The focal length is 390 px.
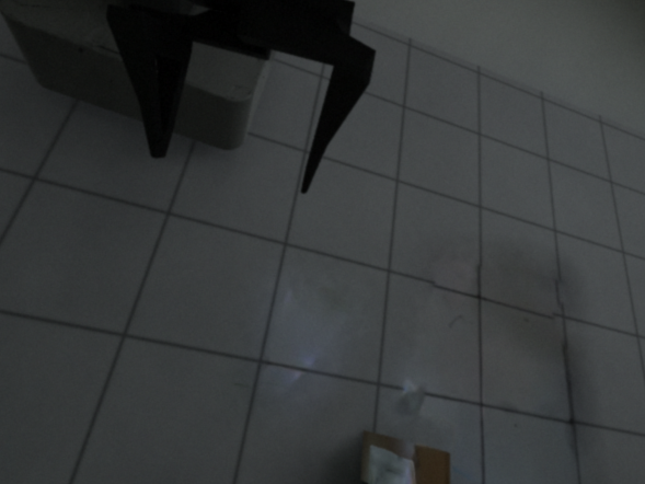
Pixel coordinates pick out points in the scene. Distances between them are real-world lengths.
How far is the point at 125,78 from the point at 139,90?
722mm

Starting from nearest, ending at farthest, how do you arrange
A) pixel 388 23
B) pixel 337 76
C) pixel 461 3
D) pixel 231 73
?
pixel 337 76 → pixel 231 73 → pixel 388 23 → pixel 461 3

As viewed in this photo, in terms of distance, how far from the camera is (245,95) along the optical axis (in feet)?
2.698

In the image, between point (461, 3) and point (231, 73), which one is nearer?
point (231, 73)

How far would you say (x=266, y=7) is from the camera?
190mm

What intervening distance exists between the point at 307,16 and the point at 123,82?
78.6 cm

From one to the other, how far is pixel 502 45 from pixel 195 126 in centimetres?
134.0

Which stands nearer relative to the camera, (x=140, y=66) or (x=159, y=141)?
(x=140, y=66)

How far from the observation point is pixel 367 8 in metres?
1.413

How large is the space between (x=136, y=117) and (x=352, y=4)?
886 millimetres

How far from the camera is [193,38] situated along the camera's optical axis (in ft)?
0.796

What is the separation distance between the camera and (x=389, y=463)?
0.602m

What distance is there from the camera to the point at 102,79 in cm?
82.6

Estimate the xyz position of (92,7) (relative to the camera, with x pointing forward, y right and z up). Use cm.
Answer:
(78.5, -46.5, 47.6)

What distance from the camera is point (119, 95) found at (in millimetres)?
864

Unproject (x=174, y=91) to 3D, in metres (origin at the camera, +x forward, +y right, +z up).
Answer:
(0.242, -0.092, 0.094)

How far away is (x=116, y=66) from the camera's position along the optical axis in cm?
78.1

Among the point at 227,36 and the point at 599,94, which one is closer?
the point at 227,36

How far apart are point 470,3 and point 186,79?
1385 mm

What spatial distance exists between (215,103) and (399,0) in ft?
3.457

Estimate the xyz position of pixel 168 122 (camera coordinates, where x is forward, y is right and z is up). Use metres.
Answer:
(0.240, -0.095, 0.074)

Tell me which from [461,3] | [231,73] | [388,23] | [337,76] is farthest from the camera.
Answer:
[461,3]

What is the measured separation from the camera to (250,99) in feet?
2.735
